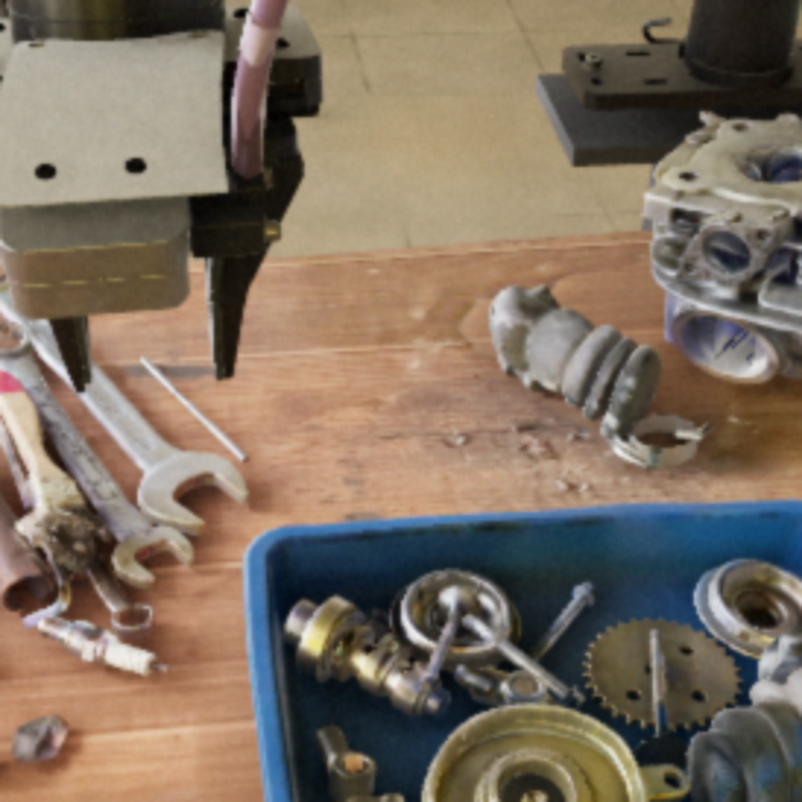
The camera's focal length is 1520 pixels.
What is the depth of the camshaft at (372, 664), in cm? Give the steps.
Actual size ≈ 6.6 cm
Edge pixels: (289, 615), (444, 707)
Apparent size = √((444 - 289)² + (707 - 615)²) = 180 px
Distance = focal length × actual size / apparent size = 1520 × 6.6 / 180 = 55.7 cm
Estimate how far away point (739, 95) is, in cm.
88.8
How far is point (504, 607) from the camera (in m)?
0.575
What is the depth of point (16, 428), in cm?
66.1
